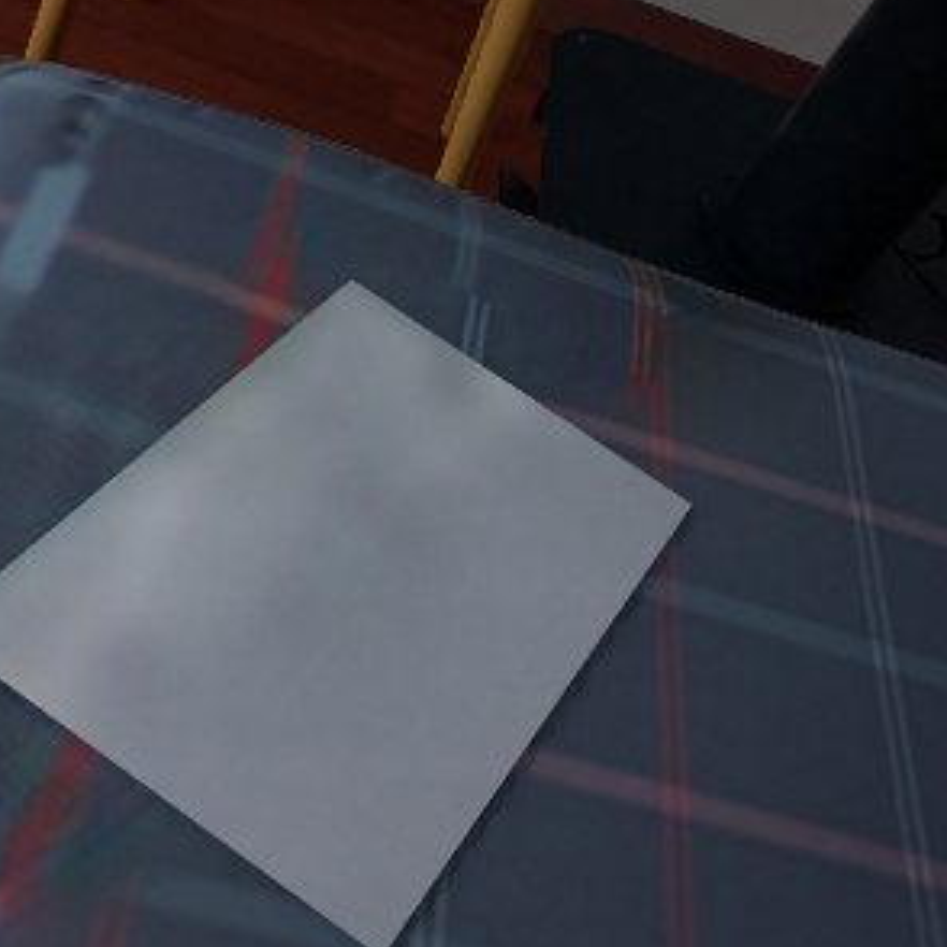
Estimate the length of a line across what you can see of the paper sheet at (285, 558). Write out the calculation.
True size ≈ 20.9 cm
Endpoints: (137, 457), (537, 730)
Size in the image = sqrt((537 - 137)^2 + (730 - 457)^2) = 484 px
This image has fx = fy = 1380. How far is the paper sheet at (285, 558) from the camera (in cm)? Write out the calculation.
Distance = focal length * true size / size in the image = 1380 * 20.9 / 484 = 59.6 cm
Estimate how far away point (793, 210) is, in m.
1.281
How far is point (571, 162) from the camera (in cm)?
136.6
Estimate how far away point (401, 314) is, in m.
0.722
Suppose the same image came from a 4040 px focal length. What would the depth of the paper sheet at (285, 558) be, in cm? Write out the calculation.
Distance = focal length * true size / size in the image = 4040 * 20.9 / 484 = 174.5 cm
